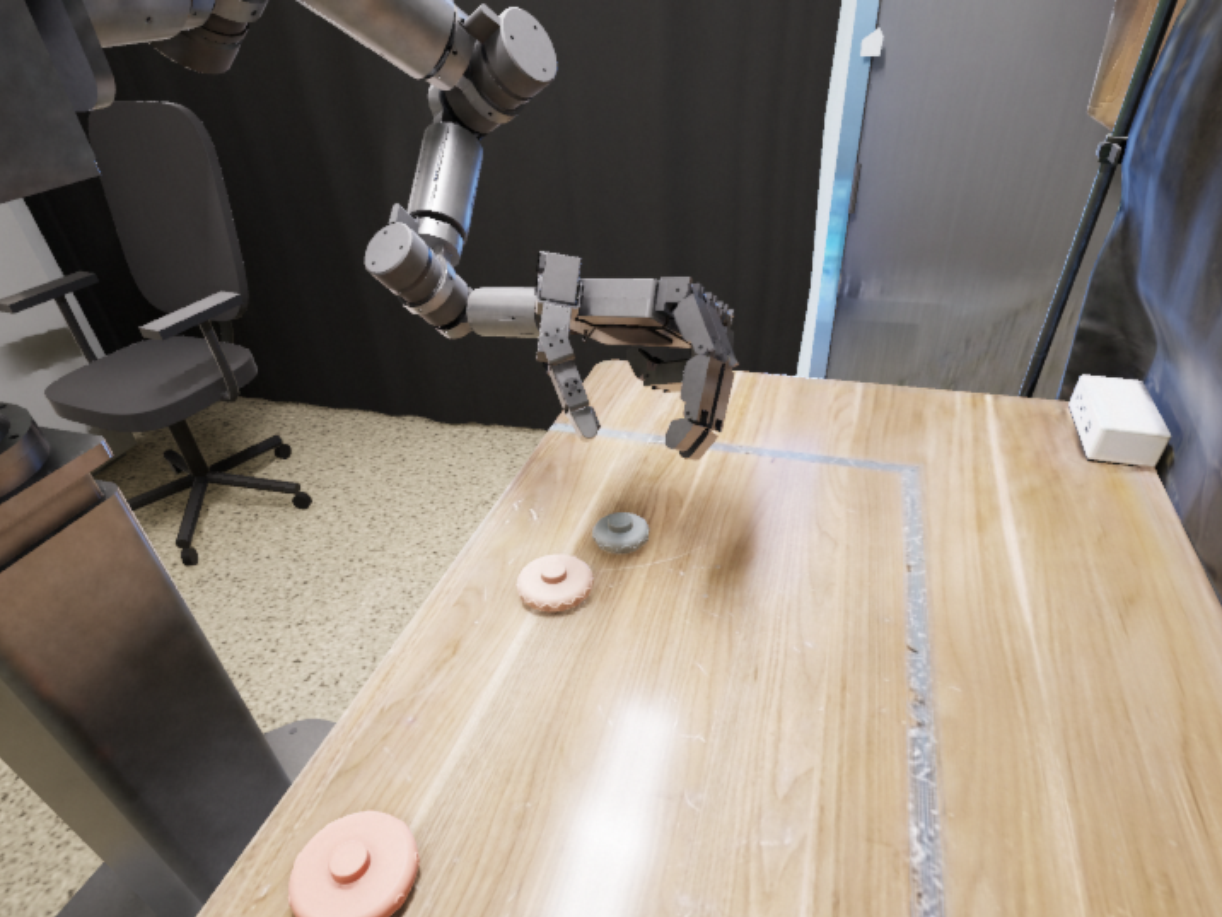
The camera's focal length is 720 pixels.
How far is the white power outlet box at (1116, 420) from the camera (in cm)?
82.0
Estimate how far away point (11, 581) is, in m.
0.496
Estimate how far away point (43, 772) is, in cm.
62.0
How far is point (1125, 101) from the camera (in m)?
0.841
